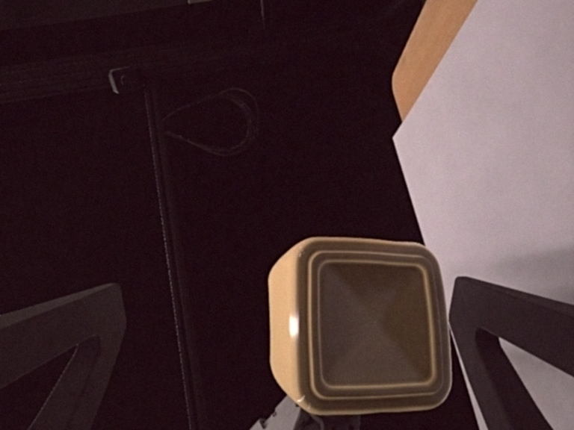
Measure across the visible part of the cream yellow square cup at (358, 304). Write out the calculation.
Real span ≈ 7.8 cm
Opposite edges: (357, 238), (362, 413)
Span in the image = √((362 − 357)² + (413 − 238)²) = 175 px
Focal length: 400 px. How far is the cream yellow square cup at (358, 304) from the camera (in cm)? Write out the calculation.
Distance = focal length × real span / span in the image = 400 × 7.8 / 175 = 17.8 cm
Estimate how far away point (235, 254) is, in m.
1.404
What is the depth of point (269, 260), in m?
1.394
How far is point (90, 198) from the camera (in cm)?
140.7
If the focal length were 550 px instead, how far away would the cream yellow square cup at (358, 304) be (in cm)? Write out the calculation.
Distance = focal length × real span / span in the image = 550 × 7.8 / 175 = 24.5 cm
